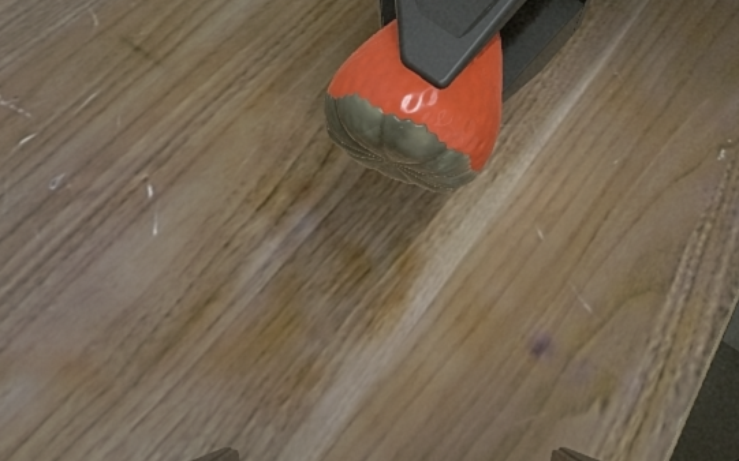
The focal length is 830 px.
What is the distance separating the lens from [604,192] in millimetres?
376

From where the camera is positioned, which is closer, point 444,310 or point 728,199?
point 444,310

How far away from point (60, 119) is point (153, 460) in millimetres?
148

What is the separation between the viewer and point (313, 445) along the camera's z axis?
0.288 meters

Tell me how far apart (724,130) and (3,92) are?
1.106 ft

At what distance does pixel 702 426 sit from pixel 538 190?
1.098 m

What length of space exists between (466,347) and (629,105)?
0.549ft

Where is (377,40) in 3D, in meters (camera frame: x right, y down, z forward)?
(0.002, -0.045, 0.195)

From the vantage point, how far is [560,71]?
41.4 centimetres

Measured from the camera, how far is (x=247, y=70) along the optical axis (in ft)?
1.228

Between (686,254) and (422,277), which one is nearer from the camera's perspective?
(422,277)

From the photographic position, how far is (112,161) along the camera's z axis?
335mm

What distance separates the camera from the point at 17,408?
0.276 meters

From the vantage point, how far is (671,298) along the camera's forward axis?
1.154ft

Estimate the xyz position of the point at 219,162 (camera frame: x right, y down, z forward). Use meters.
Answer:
(-0.062, -0.028, 0.344)

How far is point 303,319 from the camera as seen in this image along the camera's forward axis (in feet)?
1.028

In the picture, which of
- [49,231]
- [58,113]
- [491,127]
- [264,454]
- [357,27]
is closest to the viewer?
[491,127]
